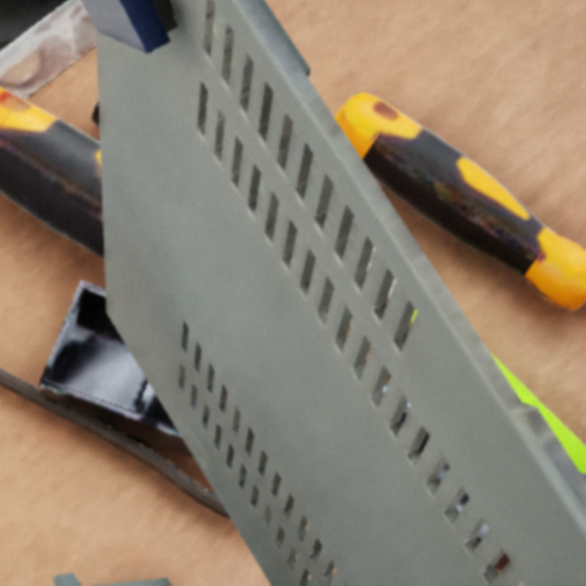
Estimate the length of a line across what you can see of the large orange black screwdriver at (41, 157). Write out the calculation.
Actual span ≈ 2.8 cm
Edge pixels: (14, 204), (64, 121)
Apparent span = √((64 - 14)² + (204 - 121)²) = 97 px
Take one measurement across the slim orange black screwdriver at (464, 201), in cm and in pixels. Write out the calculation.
Actual span ≈ 2.1 cm
Edge pixels: (443, 230), (487, 172)
Apparent span = √((487 - 443)² + (230 - 172)²) = 73 px
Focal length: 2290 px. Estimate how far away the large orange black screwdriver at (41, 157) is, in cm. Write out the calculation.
Distance from the camera = focal length · actual span / apparent span = 2290 · 2.8 / 97 = 66.1 cm
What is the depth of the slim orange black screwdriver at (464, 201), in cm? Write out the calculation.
Distance from the camera = focal length · actual span / apparent span = 2290 · 2.1 / 73 = 65.9 cm
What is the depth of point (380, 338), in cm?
30.9
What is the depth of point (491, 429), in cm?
28.1
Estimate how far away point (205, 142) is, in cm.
34.7
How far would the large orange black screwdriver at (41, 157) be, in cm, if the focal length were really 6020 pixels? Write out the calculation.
Distance from the camera = focal length · actual span / apparent span = 6020 · 2.8 / 97 = 173.8 cm
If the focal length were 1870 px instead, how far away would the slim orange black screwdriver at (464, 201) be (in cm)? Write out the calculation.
Distance from the camera = focal length · actual span / apparent span = 1870 · 2.1 / 73 = 53.8 cm
